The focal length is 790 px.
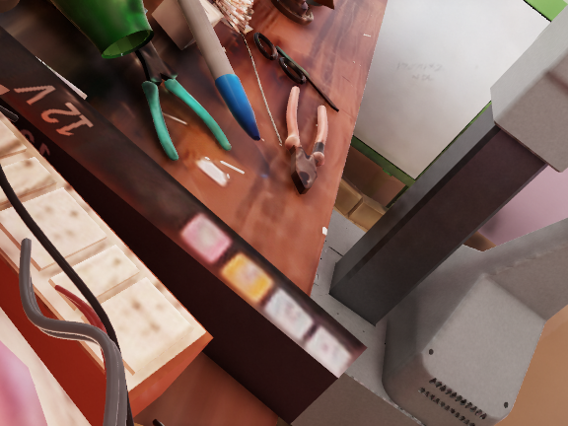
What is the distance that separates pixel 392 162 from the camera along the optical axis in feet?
7.95

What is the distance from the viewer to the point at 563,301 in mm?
1562

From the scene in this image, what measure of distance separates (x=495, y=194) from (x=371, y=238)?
277 millimetres

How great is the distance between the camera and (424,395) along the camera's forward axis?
58.48 inches

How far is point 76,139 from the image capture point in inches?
20.53

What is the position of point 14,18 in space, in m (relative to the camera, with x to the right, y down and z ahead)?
(-0.238, -0.172, 0.688)

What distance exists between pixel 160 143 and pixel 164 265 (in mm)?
194

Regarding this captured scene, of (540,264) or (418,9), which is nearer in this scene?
(540,264)

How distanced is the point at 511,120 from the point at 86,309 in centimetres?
110.4

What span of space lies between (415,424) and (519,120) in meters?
0.60

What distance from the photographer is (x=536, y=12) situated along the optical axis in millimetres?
2138

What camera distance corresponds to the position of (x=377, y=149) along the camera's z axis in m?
2.41

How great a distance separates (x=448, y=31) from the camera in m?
2.20

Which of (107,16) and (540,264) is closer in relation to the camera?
(107,16)

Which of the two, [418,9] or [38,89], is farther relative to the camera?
[418,9]

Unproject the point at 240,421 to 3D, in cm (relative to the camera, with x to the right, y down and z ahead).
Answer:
(-2.9, 13.8, 52.1)

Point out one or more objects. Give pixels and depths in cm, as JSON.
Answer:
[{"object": "green handled pliers", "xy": [154, 73], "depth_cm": 73.1}, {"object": "scissors", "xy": [284, 60], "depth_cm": 96.9}, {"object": "pink handled pliers", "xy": [301, 167], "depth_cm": 79.1}]

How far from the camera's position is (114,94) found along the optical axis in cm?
70.1
